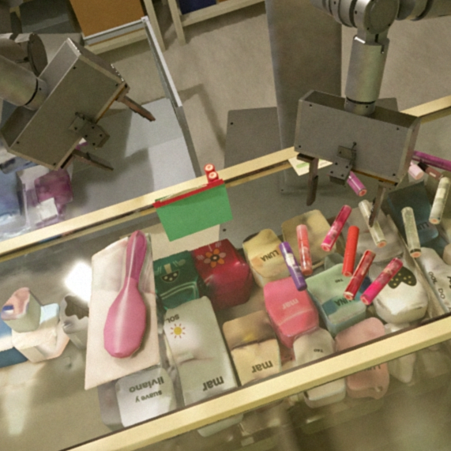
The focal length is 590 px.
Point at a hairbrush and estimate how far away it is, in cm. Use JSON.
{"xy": [109, 333], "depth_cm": 87.7}
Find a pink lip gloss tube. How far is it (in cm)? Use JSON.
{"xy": [381, 281], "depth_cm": 86.8}
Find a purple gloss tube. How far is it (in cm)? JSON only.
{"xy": [298, 275], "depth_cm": 89.5}
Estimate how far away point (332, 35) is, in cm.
121.9
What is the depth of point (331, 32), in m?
1.214
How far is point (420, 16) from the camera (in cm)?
81.6
